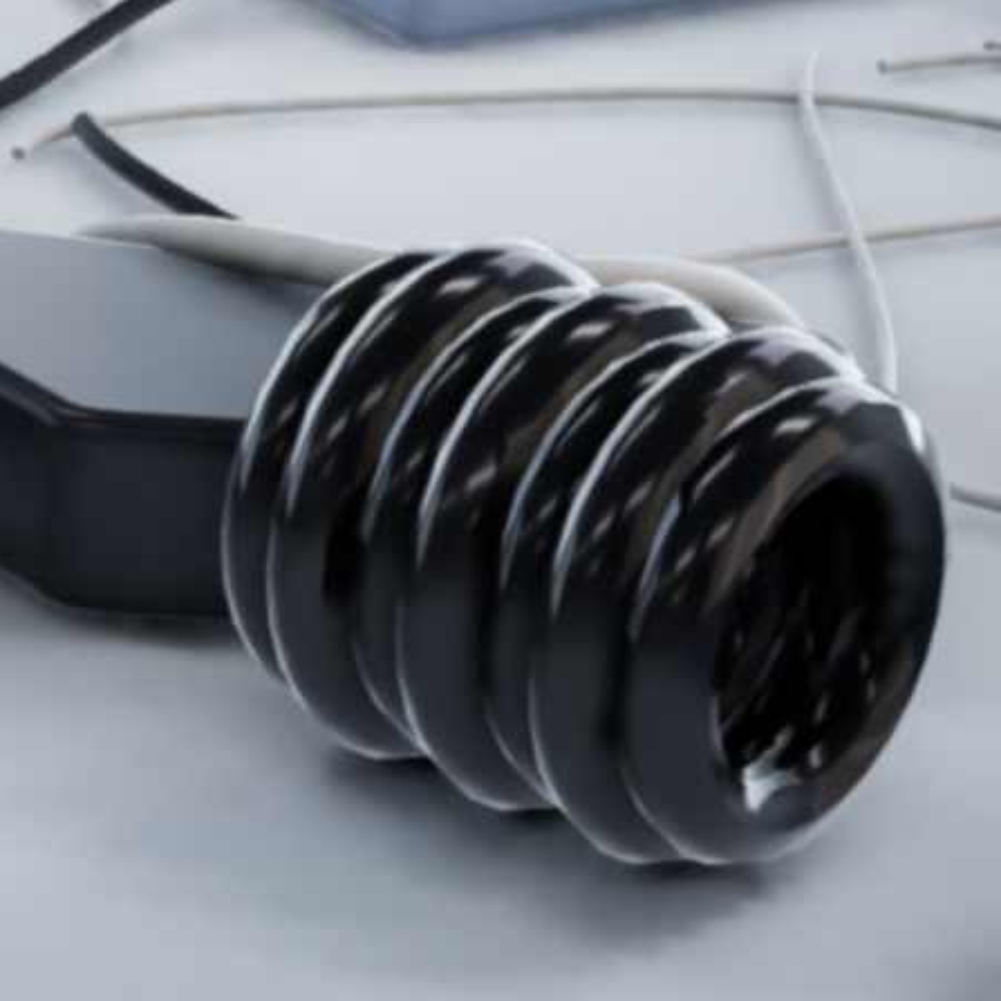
Prompt: What depth would a depth sensor at the camera report for the black coil in inches? Tell me briefly.
Response: The black coil appears at a camera distance of 23.1 inches.

Prompt: I need the width of the black coil. Answer in inches. Tell me briefly.
Response: Side to side, the width of the black coil is about 3.1 inches.

